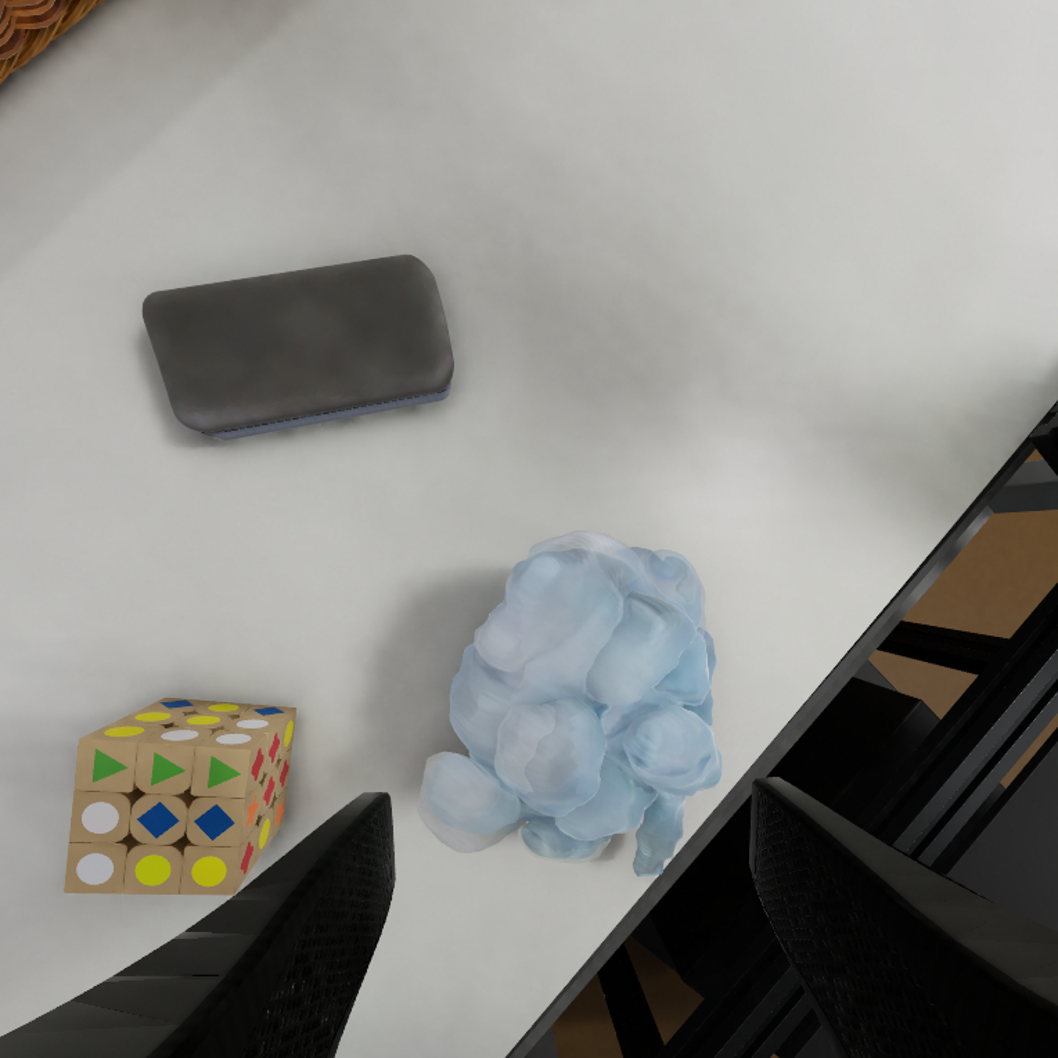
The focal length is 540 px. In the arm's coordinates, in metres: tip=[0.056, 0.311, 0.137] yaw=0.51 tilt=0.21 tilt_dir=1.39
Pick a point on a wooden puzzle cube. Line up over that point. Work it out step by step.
Wooden puzzle cube: pixel (187, 763)
Spot straight below the gripper: (537, 743)
Error right in the picture ≈ -0.121 m
Error up in the picture ≈ -0.015 m
Picture right, in the arm's axes = (cos(yaw), sin(yaw)) = (cos(0.51), sin(0.51)) = (0.873, 0.488)
Picture up, in the arm's axes = (-sin(yaw), cos(yaw)) = (-0.488, 0.873)
Move = error right × picture right + error up × picture up = -0.121 × (0.873, 0.488) + (-0.015) × (-0.488, 0.873) = (-0.098, -0.072) m
Goal = tip + move = (0.056, 0.311) + (-0.098, -0.072) = (-0.042, 0.239) m
Distance to move = √((-0.098)² + (-0.072)²) = 0.122 m
Lined up before moving (within 0.02 m)? 0.122 ≥ 0.02, so no
